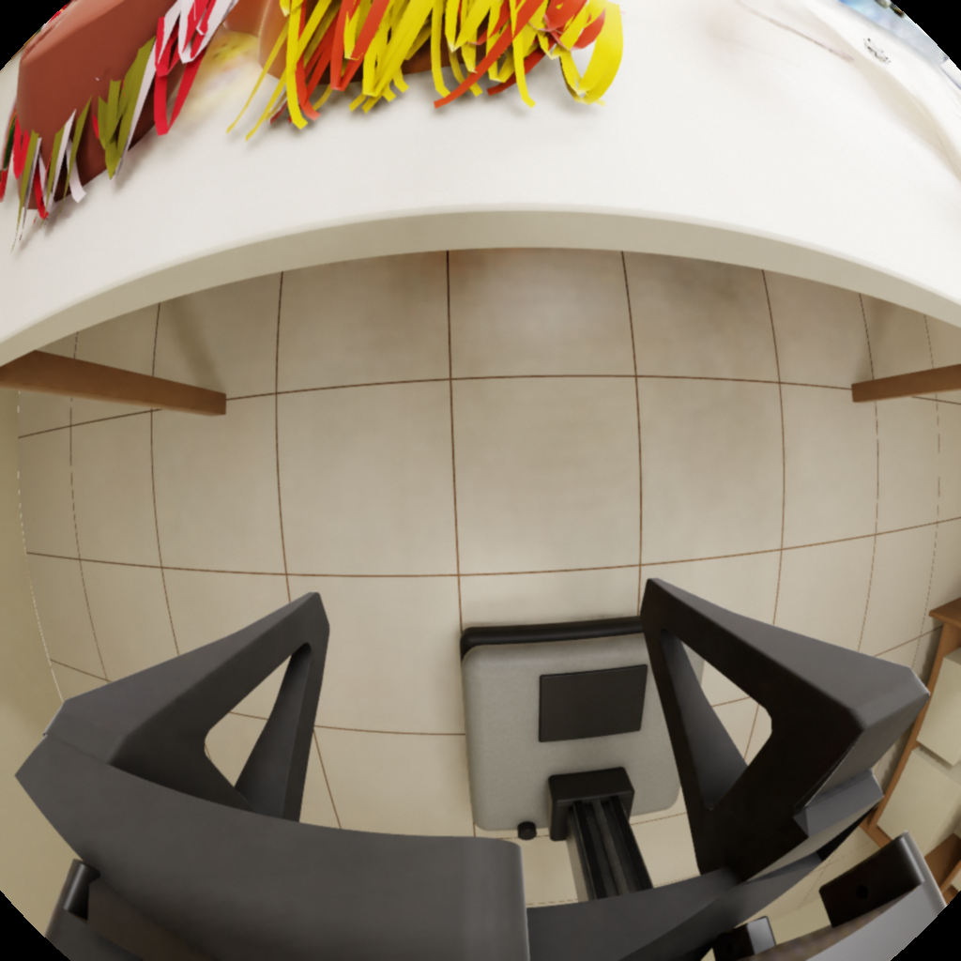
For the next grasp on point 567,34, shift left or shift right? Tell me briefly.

Right, no doubt.

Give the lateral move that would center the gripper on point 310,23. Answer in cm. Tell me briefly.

Around 6.3 centimetres left.

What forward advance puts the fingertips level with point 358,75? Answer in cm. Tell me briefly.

About 9.4 centimetres, forward only.

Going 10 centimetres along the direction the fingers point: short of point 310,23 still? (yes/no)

no

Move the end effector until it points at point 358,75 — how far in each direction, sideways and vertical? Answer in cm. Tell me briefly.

5.1 centimetres left and 18.5 centimetres up, roughly.

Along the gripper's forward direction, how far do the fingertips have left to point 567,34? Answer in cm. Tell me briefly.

About 6.9 centimetres.

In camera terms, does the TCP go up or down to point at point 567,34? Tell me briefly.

Head up to aim at point 567,34.

